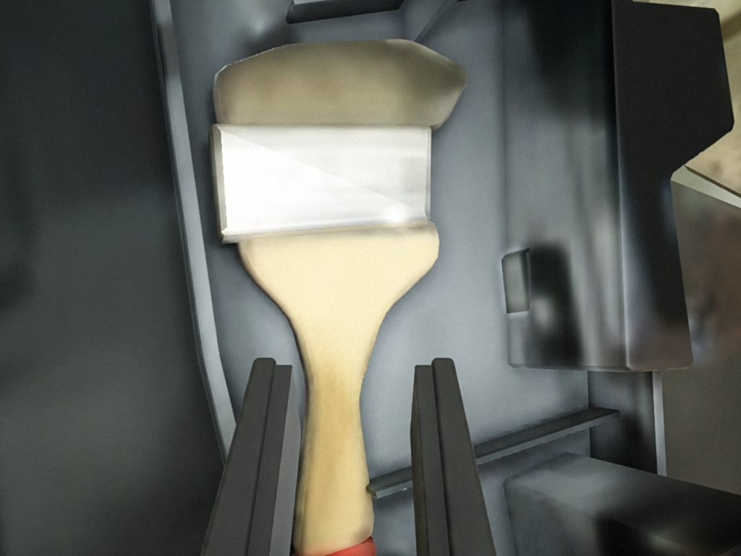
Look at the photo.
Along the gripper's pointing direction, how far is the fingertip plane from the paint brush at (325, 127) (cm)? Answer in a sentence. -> The fingertips would draw level with the paint brush at (325, 127) after a forward move of 8.1 cm.
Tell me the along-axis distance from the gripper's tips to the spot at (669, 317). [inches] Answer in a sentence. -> Depth-wise, along the approach, the spot at (669, 317) lies in front of the fingers by 1.3 in.
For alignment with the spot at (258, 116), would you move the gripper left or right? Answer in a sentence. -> To bring the tool in line with the spot at (258, 116), nudge it left.
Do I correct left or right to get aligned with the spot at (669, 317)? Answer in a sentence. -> To reach the spot at (669, 317), the hand has to go right.
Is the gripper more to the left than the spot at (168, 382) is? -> Nope.
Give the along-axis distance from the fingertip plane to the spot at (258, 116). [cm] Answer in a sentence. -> In the gripper's forward direction, the gap from the tips to the spot at (258, 116) measures 8.0 cm.
